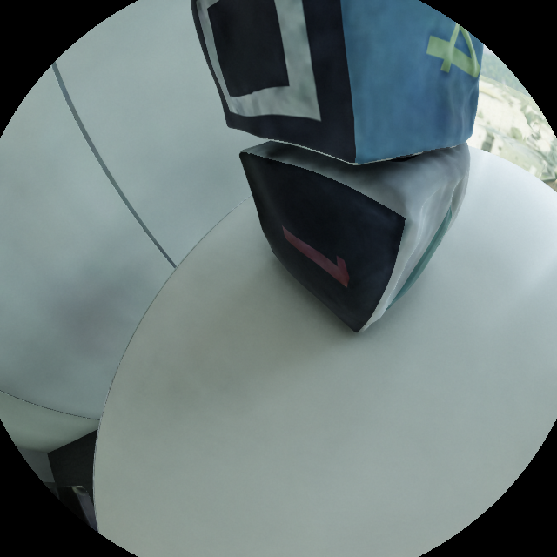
d_depth(the point at (493, 272), the point at (455, 369)) - 2.3 cm
the point at (442, 169) distance from viewpoint - 4.2 cm
farther from viewpoint the point at (483, 242) vs the point at (379, 459) - the point at (483, 242)
sensor-to-point at (225, 312) distance - 12.2 cm
Euclidean the point at (455, 369)–the point at (493, 272) - 8.7 cm
Euclidean distance the point at (225, 312) to the point at (379, 459) - 11.3 cm
